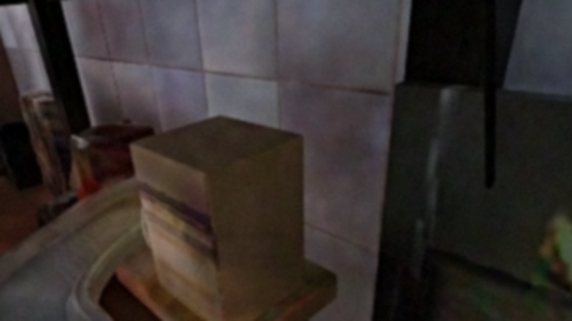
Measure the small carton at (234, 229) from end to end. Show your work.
Actual size ≈ 22.8 cm
Opposite edges: (211, 117), (254, 319)
Apparent size = √((254 - 211)² + (319 - 117)²) = 207 px
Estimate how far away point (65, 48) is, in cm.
114.7
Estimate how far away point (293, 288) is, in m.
0.48
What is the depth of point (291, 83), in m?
0.66
